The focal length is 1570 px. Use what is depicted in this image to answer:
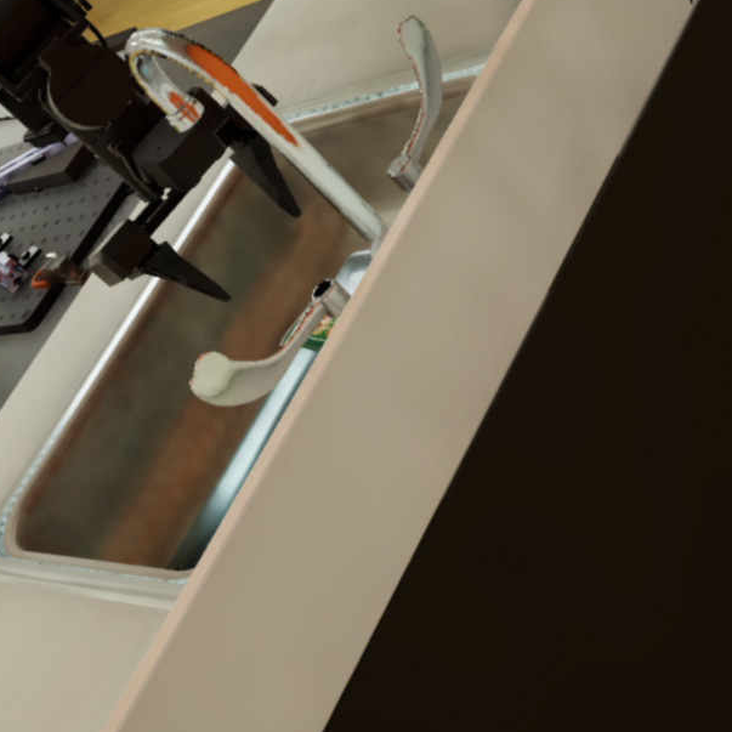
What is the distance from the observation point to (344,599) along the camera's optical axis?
2.671ft

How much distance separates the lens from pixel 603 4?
95.7 centimetres

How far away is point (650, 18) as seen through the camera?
984mm

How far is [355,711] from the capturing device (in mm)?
815

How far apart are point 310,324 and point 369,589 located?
0.19 m

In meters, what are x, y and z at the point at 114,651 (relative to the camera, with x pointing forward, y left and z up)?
(0.983, 0.157, -0.179)

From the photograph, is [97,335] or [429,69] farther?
[97,335]

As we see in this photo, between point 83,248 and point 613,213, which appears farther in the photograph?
point 83,248

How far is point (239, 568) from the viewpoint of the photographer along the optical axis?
77.3cm

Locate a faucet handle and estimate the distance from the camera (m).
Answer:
(231, 376), 0.914 m

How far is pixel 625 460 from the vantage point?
952 mm

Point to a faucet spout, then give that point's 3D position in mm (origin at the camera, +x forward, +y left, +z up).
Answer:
(340, 193), at (942, 15, 104)

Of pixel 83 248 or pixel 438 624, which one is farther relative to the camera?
pixel 83 248

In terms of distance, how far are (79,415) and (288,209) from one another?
23.3cm

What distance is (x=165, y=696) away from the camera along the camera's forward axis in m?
0.74

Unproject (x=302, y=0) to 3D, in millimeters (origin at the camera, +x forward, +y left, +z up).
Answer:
(1506, 61, 352)

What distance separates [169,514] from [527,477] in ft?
1.48

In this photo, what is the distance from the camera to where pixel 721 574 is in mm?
1006

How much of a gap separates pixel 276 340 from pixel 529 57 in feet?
1.59
